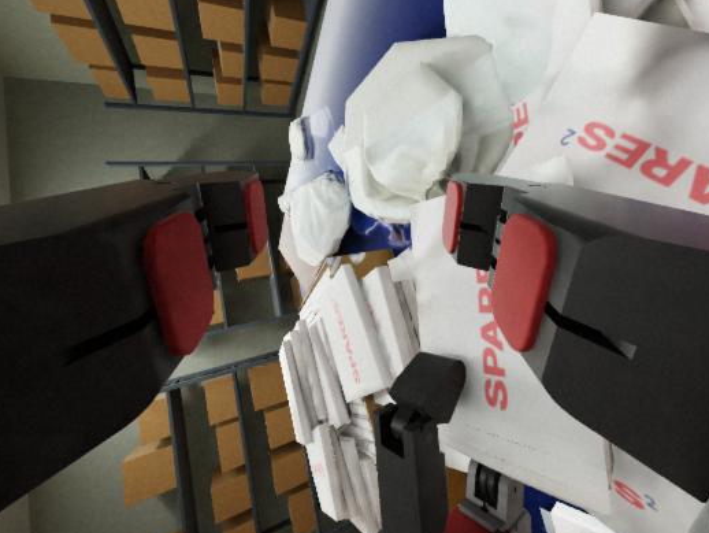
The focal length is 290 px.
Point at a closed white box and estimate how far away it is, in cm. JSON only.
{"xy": [342, 311], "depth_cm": 49.1}
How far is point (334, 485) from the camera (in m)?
0.481
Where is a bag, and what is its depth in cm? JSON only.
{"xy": [315, 233], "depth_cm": 72.8}
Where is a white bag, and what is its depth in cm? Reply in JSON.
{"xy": [493, 55], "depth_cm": 27.5}
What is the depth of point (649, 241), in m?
0.048
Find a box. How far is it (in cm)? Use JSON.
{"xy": [349, 506], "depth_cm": 47.5}
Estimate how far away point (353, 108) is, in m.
0.561
